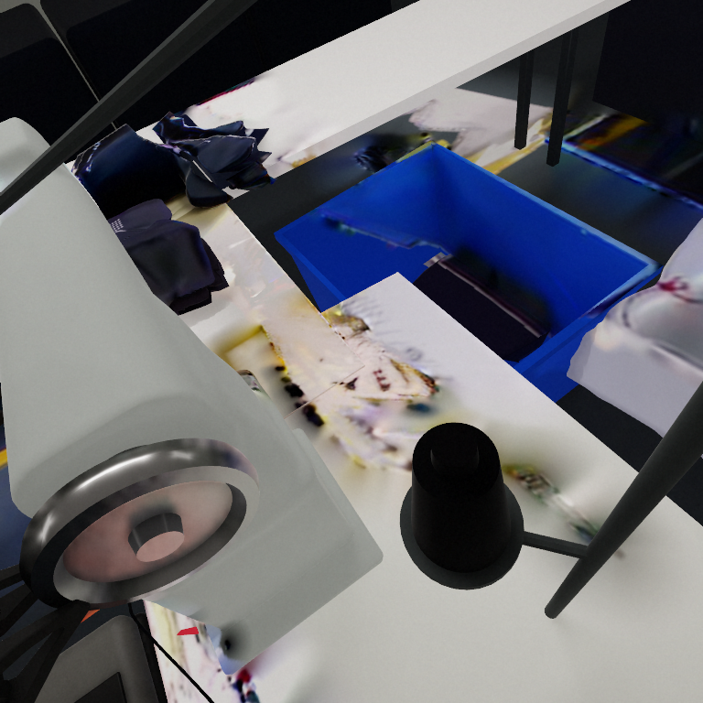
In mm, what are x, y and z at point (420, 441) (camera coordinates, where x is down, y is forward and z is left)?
(52, 282, -40)

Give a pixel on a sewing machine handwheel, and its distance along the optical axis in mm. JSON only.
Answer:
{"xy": [94, 555], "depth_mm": 284}

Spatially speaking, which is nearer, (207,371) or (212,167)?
(207,371)

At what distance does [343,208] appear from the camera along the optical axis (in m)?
1.51

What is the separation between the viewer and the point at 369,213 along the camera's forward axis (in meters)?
1.57

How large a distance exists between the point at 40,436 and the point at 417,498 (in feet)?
0.75

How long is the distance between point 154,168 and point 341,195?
1.828 ft

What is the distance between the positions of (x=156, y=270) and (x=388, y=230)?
0.97 metres

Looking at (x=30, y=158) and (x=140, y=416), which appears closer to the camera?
(x=140, y=416)

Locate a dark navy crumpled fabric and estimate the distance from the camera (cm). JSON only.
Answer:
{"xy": [226, 152], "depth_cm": 113.5}

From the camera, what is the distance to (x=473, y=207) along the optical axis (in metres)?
1.54

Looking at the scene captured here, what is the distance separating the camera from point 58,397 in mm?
305

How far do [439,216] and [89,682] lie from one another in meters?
1.67

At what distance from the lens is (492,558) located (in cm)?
33.0

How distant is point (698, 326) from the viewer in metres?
0.98

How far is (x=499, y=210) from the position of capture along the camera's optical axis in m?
1.45

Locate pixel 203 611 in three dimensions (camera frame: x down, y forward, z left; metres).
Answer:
(0.277, 0.518, 0.158)

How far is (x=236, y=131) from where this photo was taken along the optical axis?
122.2cm

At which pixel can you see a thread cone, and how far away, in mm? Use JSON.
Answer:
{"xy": [448, 483], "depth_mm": 261}

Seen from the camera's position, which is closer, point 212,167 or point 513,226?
point 212,167
